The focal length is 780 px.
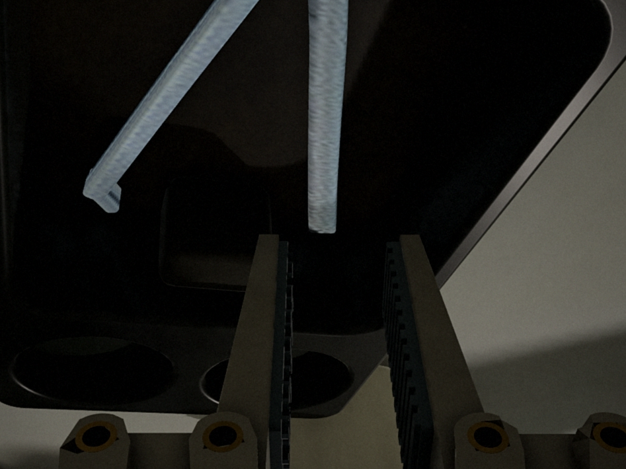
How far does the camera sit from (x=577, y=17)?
0.193 m

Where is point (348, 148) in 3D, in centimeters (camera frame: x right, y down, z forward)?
(1.3, -3.1, 27.7)

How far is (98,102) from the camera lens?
24.9 centimetres

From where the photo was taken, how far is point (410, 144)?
0.278 meters

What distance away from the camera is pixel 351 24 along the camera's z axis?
0.759ft

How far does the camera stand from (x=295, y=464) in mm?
396

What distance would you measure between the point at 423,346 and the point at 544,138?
93 millimetres

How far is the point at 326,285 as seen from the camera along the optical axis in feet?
0.991

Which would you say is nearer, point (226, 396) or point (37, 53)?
point (226, 396)

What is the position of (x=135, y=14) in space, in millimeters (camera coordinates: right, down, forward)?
(-50, -63, 222)

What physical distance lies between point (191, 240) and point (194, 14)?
76 mm

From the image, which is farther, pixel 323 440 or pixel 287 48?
pixel 323 440

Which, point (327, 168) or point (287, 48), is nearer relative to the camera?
point (287, 48)

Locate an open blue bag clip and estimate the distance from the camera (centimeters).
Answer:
(169, 82), 22.5 centimeters

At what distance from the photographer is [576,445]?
0.381 ft

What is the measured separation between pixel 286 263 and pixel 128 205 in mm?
148

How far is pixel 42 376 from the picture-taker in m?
0.318

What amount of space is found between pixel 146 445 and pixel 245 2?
12.8 centimetres
